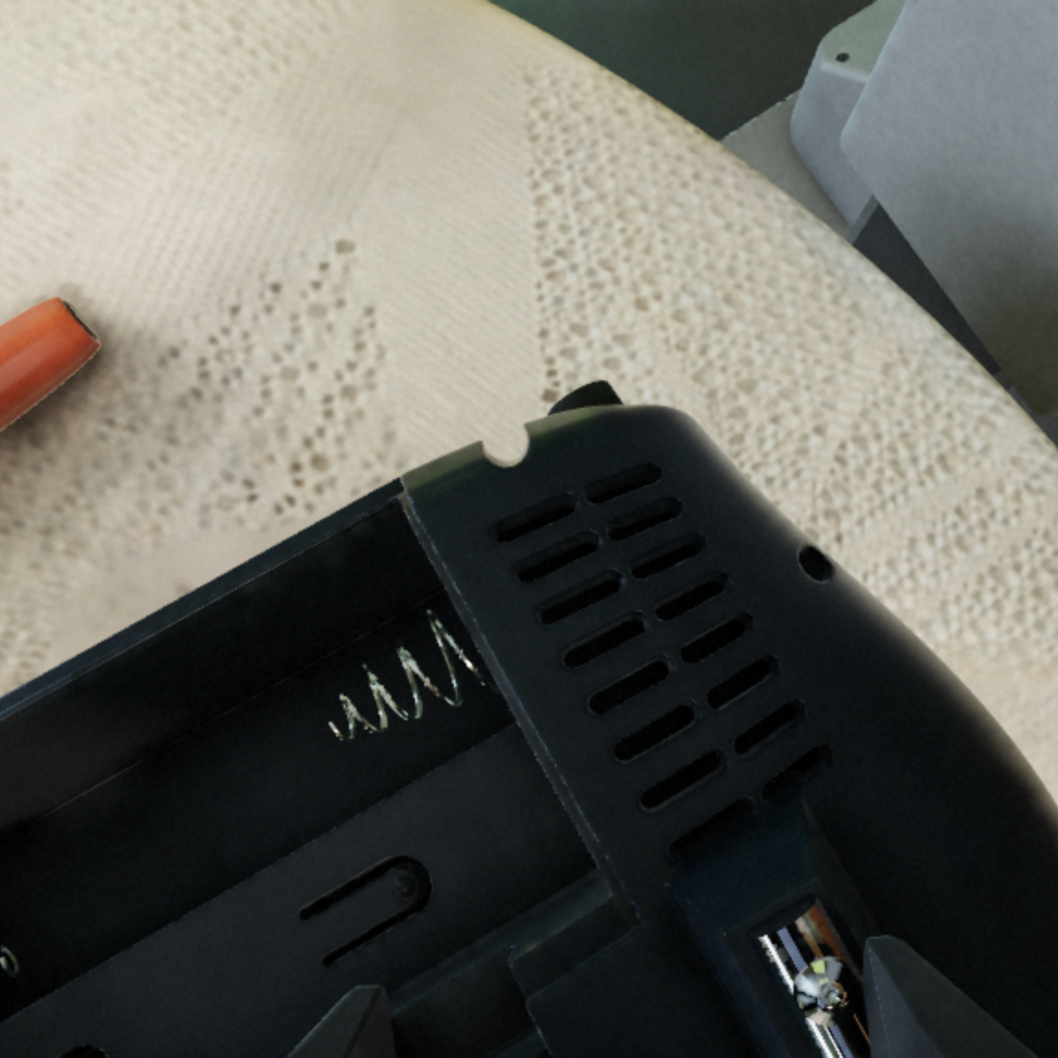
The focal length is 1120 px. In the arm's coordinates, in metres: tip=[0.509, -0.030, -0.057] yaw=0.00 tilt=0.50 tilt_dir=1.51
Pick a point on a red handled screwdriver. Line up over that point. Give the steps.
Red handled screwdriver: pixel (21, 355)
Spot straight below the gripper: (621, 981)
Offset right in the image ≈ -0.150 m
Offset up in the image ≈ 0.123 m
Image right, in the arm's axes = (cos(yaw), sin(yaw)) = (cos(0.00), sin(0.00)) = (1.000, 0.000)
Image up, in the arm's axes = (-sin(yaw), cos(yaw)) = (0.000, 1.000)
Move = offset right × image right + offset up × image up = -0.150 × (1.000, 0.000) + 0.123 × (0.000, 1.000) = (-0.150, 0.123) m
Goal = tip + move = (0.509, -0.030) + (-0.150, 0.123) = (0.359, 0.093) m
Distance to move = √((-0.150)² + 0.123²) = 0.194 m
Lined up already (within 0.02 m)? 0.194 ≥ 0.02, so no
